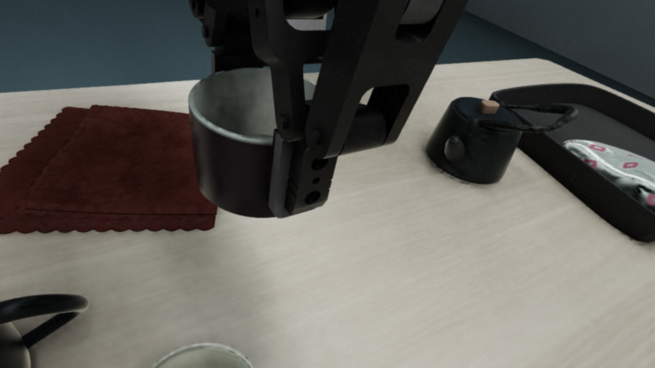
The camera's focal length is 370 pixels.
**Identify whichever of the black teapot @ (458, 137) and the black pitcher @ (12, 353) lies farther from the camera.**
The black teapot is more distant.

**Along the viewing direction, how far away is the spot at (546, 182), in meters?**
Its depth is about 0.432 m.

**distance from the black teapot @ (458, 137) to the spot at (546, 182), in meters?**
They're about 0.151 m apart.

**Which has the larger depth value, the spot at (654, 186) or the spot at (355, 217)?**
It's the spot at (654, 186).

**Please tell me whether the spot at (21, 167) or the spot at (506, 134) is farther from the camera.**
Looks like the spot at (506, 134).

